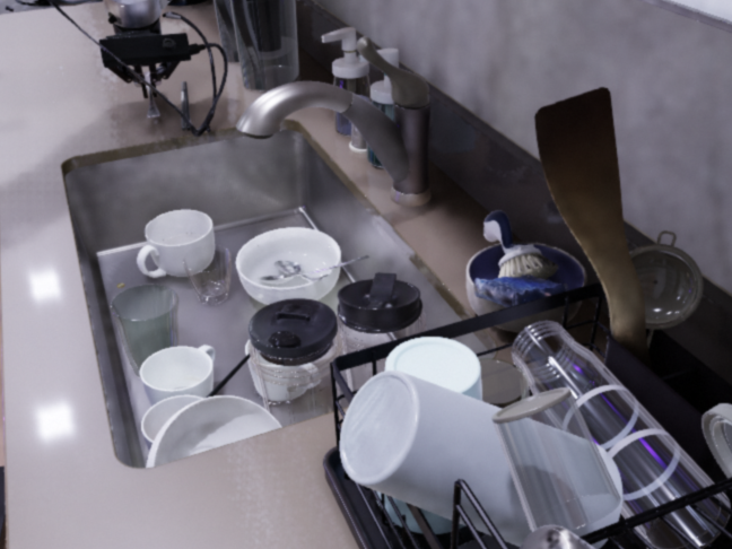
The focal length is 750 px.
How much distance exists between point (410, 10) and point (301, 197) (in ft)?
1.343

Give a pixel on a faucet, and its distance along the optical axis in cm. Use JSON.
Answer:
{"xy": [411, 121], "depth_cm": 97.8}

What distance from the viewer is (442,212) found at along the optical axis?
1023 millimetres

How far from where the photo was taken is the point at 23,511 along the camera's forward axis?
62.2 cm

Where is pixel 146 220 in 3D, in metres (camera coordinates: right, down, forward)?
(-0.384, -0.093, 1.319)

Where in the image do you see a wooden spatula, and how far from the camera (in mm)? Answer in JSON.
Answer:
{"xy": [567, 172], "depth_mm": 584}

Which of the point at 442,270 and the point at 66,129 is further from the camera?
the point at 66,129

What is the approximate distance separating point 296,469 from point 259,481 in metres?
0.034

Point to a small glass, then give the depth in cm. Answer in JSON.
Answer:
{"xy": [211, 277], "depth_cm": 114.3}

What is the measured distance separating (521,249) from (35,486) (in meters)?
0.528

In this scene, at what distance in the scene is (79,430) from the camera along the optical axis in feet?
2.293

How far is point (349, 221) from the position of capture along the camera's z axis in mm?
1202

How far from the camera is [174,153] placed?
4.212ft

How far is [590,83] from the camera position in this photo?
79.1 cm

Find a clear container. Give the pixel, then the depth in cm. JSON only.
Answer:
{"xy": [561, 463], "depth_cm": 36.3}

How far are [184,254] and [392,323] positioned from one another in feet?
1.701

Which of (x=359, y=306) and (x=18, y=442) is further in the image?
(x=359, y=306)

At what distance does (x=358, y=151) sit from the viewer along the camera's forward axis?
3.902ft

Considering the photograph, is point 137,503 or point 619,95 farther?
point 619,95

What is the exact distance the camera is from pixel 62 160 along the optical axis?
120.2 centimetres

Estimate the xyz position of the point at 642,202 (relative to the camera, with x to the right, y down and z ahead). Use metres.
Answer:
(0.279, -0.072, 0.756)

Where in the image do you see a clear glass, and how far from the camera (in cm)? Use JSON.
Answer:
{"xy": [131, 307], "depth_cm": 102.9}
